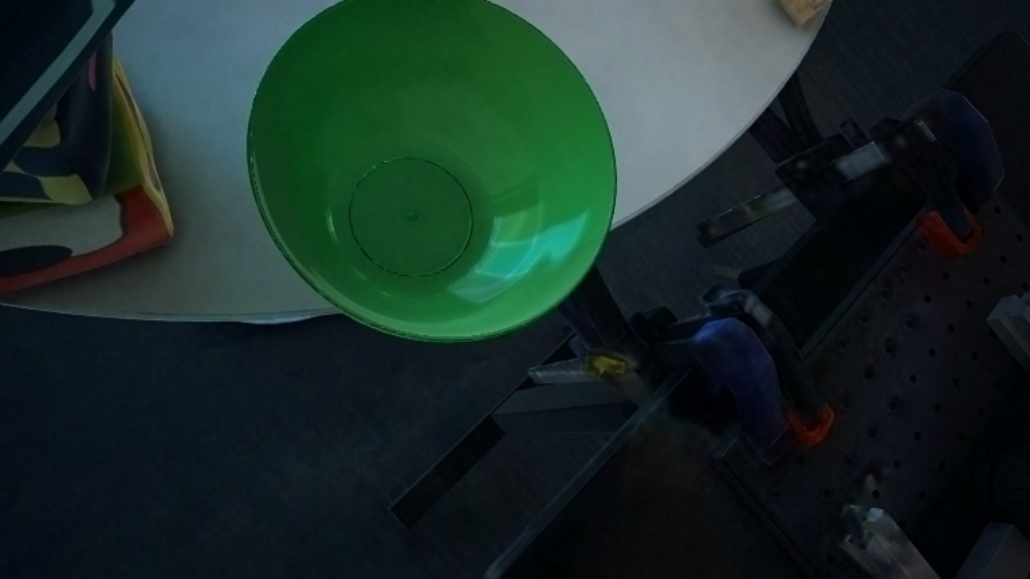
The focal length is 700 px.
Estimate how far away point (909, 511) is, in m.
0.430
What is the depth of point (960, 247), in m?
0.464
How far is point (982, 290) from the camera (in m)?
0.483
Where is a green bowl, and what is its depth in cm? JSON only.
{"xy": [384, 182], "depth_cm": 36.2}
